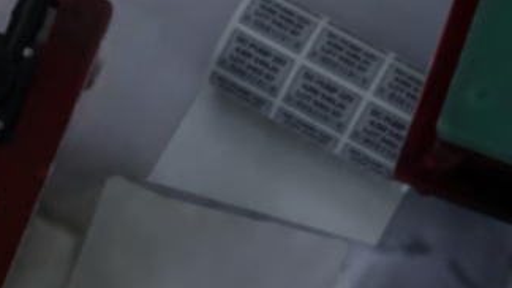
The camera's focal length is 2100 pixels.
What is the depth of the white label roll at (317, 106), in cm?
90.4
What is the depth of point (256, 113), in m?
0.930
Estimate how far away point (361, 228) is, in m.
0.915
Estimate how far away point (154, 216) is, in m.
0.910
